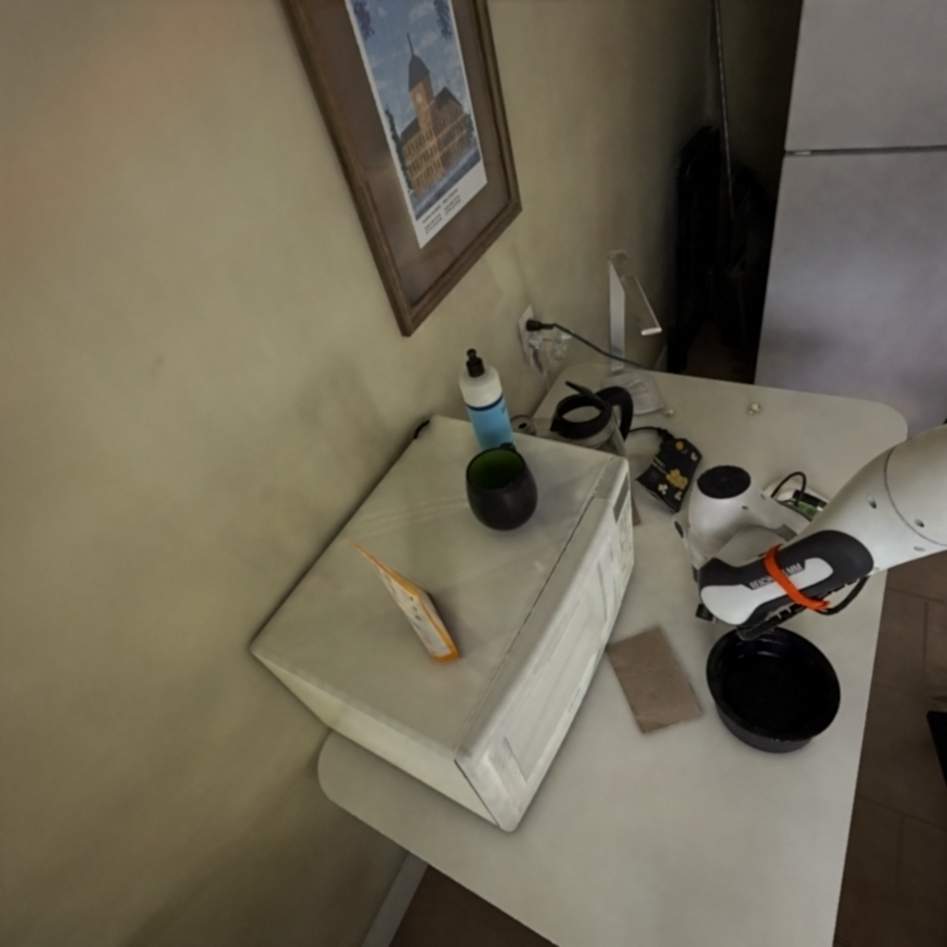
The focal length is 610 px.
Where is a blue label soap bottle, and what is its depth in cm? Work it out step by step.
Location: (495, 417)
Opposite edges: (468, 412), (504, 403)
Apparent size = √((504 - 468)² + (412 - 403)²) = 37 px
Real size ≈ 5.8 cm
Depth = focal length · real size / apparent size = 610 · 5.8 / 37 = 95.6 cm
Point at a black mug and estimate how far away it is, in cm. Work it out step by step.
Location: (494, 483)
Opposite edges: (484, 450), (517, 528)
Apparent size = √((517 - 484)² + (528 - 450)²) = 85 px
Real size ≈ 12.6 cm
Depth = focal length · real size / apparent size = 610 · 12.6 / 85 = 90.4 cm
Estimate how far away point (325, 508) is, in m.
0.98
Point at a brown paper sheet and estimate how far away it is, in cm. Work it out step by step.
Location: (654, 682)
Opposite edges: (633, 635), (673, 724)
Apparent size = √((673 - 633)² + (724 - 635)²) = 98 px
Real size ≈ 16.4 cm
Depth = focal length · real size / apparent size = 610 · 16.4 / 98 = 102.1 cm
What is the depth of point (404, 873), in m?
1.49
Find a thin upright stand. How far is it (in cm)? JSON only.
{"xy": [622, 283], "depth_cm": 117.8}
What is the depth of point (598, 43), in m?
1.48
